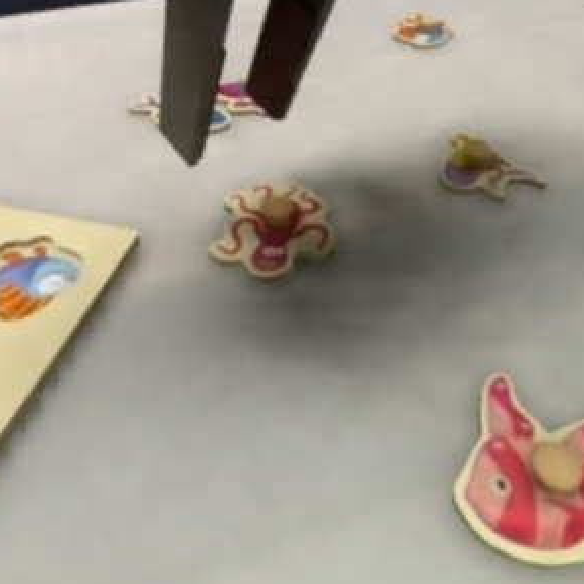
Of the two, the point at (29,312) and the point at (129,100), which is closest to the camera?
the point at (29,312)
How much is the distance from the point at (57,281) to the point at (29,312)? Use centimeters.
1.6 centimeters
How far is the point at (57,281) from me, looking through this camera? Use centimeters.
22.8 centimeters
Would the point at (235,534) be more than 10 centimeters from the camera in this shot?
yes
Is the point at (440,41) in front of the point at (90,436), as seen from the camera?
no
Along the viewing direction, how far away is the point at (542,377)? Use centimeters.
19.6 centimeters
